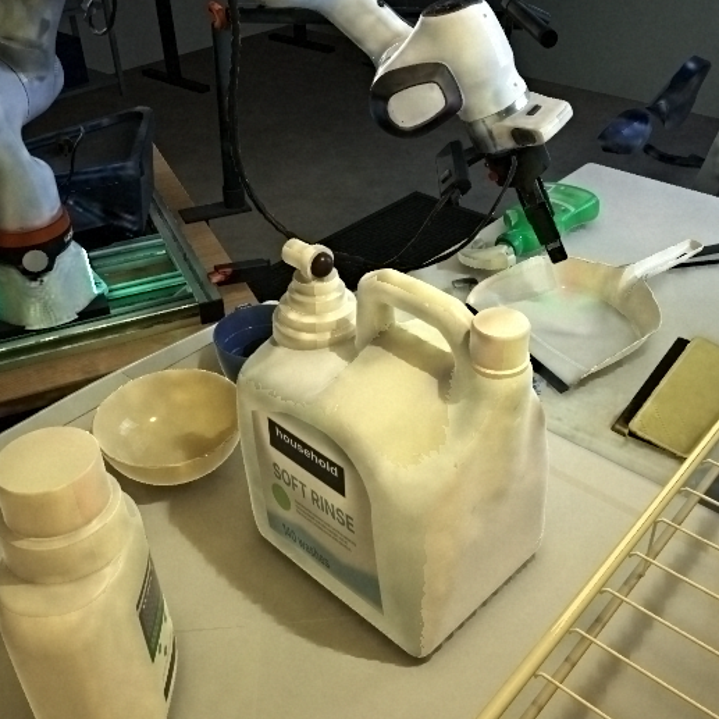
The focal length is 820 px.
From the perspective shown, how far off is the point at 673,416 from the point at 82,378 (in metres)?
0.82

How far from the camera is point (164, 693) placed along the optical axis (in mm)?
575

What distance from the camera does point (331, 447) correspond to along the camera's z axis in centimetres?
56.3

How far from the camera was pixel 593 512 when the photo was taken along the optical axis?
0.74m

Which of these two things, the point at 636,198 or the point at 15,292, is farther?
the point at 636,198

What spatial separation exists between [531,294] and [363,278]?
0.66m

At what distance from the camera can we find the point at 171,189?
68.69 inches

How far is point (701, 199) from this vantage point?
4.770 ft

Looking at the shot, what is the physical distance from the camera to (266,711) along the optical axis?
1.950 feet

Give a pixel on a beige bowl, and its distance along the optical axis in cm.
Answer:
(171, 413), 84.3 cm

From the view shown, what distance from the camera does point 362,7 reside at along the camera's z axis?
39.99 inches

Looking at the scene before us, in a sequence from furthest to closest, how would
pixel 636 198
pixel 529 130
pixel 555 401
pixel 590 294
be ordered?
pixel 636 198 → pixel 590 294 → pixel 555 401 → pixel 529 130

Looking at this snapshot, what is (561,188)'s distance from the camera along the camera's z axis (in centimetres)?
136.6

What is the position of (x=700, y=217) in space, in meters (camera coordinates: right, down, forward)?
(0.586, -0.244, 1.397)

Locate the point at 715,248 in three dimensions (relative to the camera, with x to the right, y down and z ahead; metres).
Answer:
(0.562, -0.175, 1.283)

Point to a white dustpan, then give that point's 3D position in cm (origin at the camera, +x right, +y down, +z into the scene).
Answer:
[619,317], at (36.3, -5.8, 114.1)

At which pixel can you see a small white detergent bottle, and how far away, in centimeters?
(88, 591), 48.0 centimeters

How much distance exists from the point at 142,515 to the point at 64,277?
60.1 centimetres

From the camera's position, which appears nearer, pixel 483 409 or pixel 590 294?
pixel 483 409

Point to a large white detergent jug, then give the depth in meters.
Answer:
(433, 461), 0.532 meters

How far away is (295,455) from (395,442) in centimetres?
9.6
